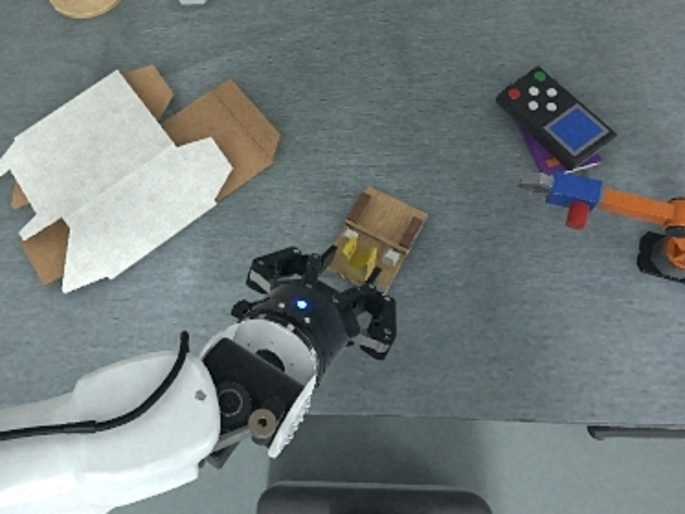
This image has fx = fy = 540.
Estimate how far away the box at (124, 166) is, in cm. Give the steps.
Real size ≈ 30.2 cm
Opposite edges: (20, 236), (240, 90)
Apparent size = √((240 − 20)² + (236 − 90)²) = 264 px
Distance = focal length × real size / apparent size = 540 × 30.2 / 264 = 61.8 cm
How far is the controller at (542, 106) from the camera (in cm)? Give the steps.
Real size ≈ 11.5 cm
Opposite edges: (514, 81), (595, 153)
Apparent size = √((595 − 514)² + (153 − 81)²) = 108 px
Distance = focal length × real size / apparent size = 540 × 11.5 / 108 = 57.5 cm
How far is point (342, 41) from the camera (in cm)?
68.2
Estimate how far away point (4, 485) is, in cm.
29.0
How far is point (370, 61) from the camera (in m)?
0.666
